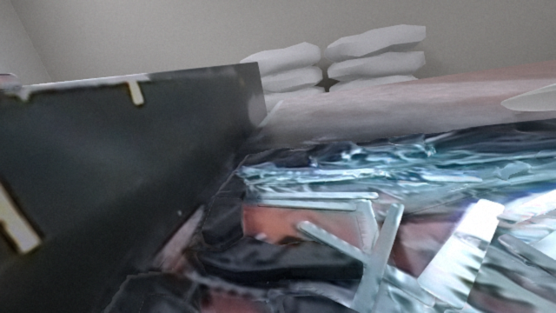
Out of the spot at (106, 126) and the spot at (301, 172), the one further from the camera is the spot at (301, 172).
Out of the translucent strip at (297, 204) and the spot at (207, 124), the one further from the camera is the spot at (207, 124).
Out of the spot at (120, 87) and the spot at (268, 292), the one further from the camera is the spot at (120, 87).
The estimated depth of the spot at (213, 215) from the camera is 20.5 cm.
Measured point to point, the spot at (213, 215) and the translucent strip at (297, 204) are 8.1 cm apart.
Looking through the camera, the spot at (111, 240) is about 17.4 cm away.
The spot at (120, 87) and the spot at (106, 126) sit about 3.9 cm from each other.
